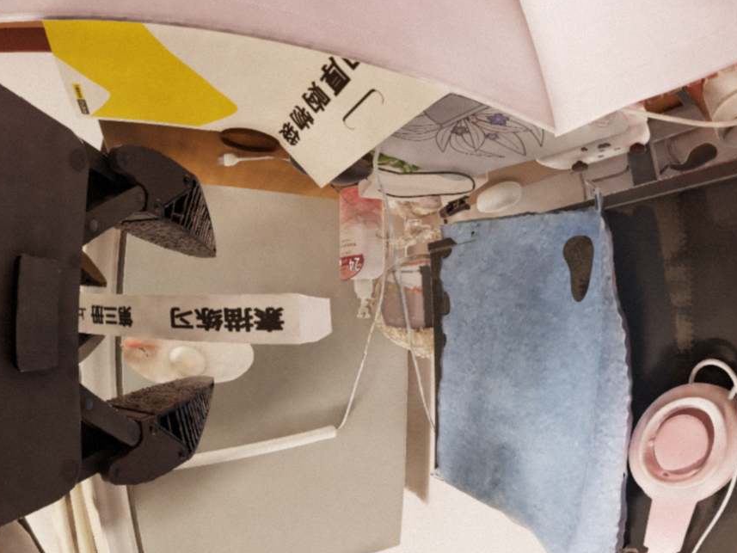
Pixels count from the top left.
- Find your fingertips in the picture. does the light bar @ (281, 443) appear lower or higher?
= lower
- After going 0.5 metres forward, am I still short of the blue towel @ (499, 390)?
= no
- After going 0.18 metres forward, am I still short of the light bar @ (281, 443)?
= yes
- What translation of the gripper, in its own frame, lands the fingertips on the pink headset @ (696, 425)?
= right 0.305 metres; down 0.084 metres; forward 0.009 metres
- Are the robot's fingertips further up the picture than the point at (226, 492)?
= yes
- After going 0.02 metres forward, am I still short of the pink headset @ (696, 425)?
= no
